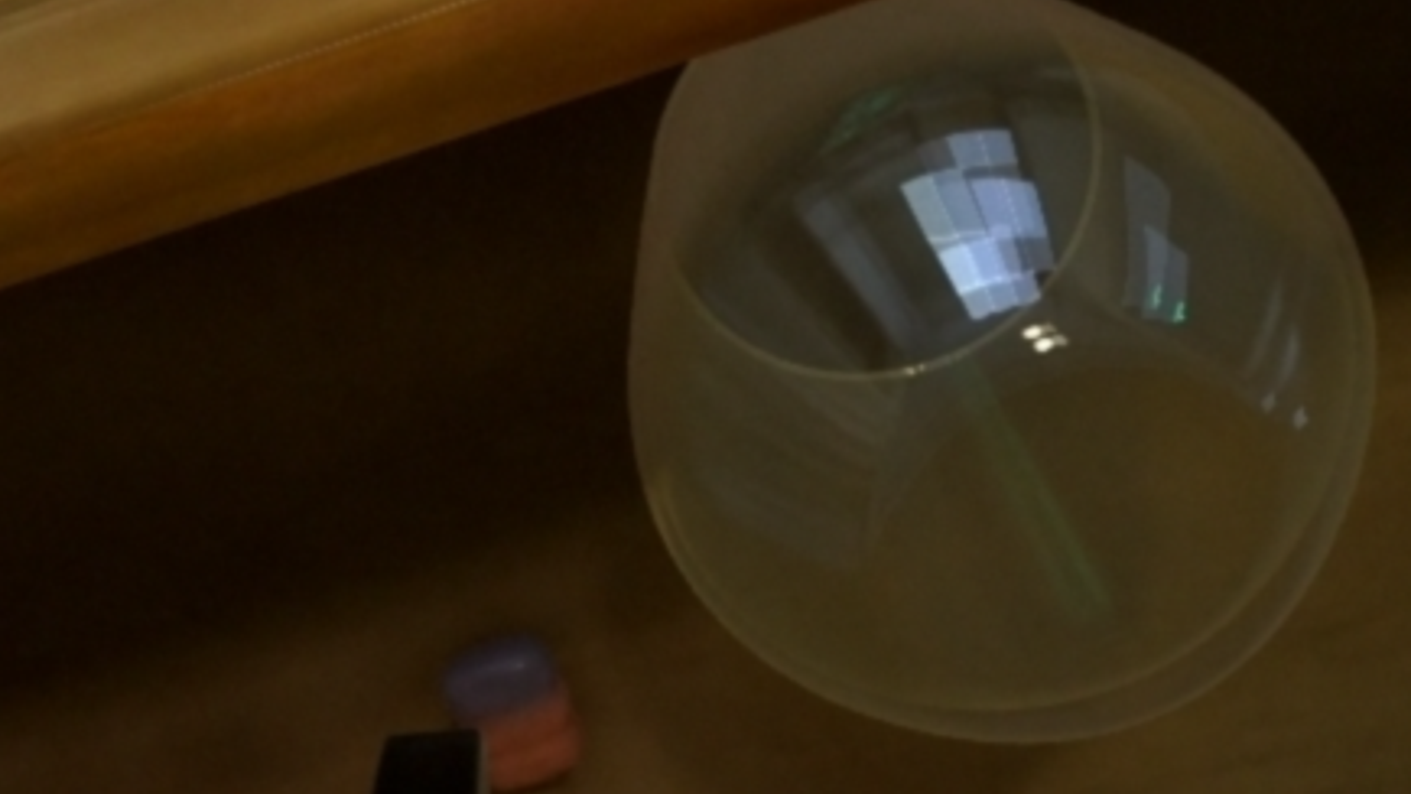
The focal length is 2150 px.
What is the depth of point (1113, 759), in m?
0.377
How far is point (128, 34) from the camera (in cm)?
18.3
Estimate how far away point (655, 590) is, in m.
0.354
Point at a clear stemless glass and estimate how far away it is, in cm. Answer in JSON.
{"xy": [882, 421], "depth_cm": 22.1}
